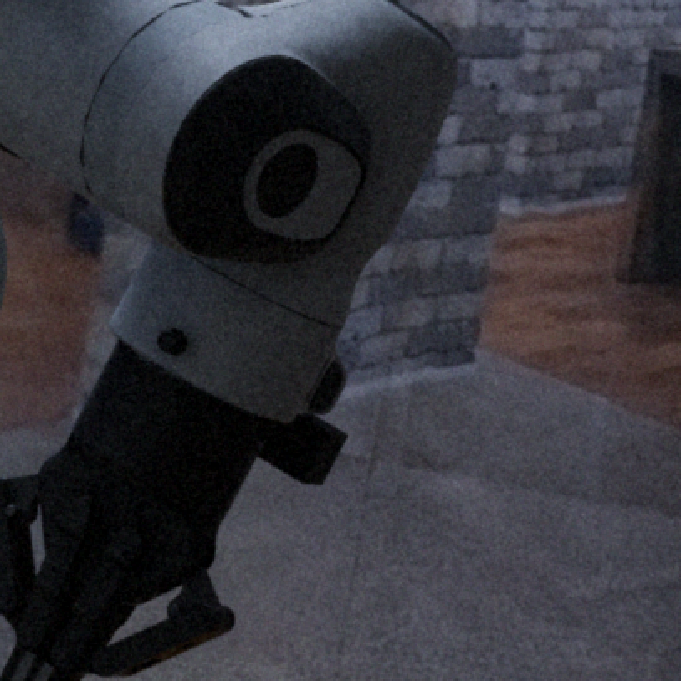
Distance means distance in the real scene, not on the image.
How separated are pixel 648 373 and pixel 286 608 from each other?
0.884ft

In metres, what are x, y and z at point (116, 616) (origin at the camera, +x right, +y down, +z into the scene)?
(-0.095, 0.117, 1.888)

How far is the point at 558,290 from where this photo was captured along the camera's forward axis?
2390 mm

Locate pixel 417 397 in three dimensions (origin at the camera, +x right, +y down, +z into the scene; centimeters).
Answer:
(4.2, 3.1, 244.1)

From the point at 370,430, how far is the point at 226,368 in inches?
24.56

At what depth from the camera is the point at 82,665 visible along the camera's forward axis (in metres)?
1.882

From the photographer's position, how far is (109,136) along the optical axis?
1761mm

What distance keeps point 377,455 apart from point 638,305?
187mm

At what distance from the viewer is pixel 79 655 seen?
1.878 m

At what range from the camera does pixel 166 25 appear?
176.8cm

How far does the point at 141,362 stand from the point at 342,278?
0.090 meters

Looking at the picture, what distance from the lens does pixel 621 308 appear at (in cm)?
236.1

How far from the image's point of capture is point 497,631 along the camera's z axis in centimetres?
239.6

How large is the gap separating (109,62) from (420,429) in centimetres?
70.5

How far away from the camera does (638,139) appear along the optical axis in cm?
236.4

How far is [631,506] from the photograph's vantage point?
234.6 cm

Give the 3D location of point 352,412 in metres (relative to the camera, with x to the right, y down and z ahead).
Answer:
(0.006, 0.040, 2.468)
